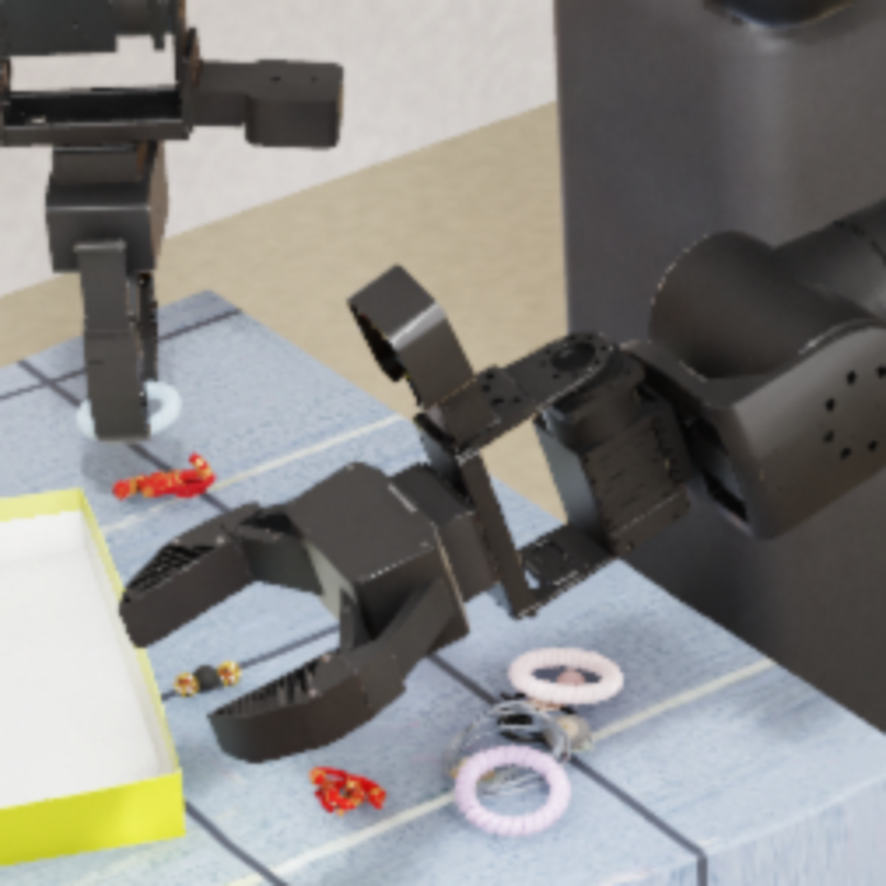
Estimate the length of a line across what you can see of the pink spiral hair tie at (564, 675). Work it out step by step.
Real size ≈ 5.6 cm
Edges: (507, 675), (623, 675)
Size in pixels = 623 − 507 = 116 px
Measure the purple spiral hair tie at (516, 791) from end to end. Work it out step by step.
Real size ≈ 5.3 cm
Edges: (456, 791), (569, 791)
Size in pixels = 569 − 456 = 113 px
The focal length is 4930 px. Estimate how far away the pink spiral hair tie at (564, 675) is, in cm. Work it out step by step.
Depth = focal length × real size / size in pixels = 4930 × 5.6 / 116 = 238.0 cm
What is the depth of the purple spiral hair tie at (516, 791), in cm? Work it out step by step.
Depth = focal length × real size / size in pixels = 4930 × 5.3 / 113 = 231.2 cm
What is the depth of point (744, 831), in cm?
229.8
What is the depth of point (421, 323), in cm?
207.1
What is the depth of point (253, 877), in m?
2.300
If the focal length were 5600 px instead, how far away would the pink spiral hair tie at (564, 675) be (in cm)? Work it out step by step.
Depth = focal length × real size / size in pixels = 5600 × 5.6 / 116 = 270.3 cm
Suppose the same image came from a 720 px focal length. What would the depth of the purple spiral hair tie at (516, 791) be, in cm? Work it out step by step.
Depth = focal length × real size / size in pixels = 720 × 5.3 / 113 = 33.8 cm
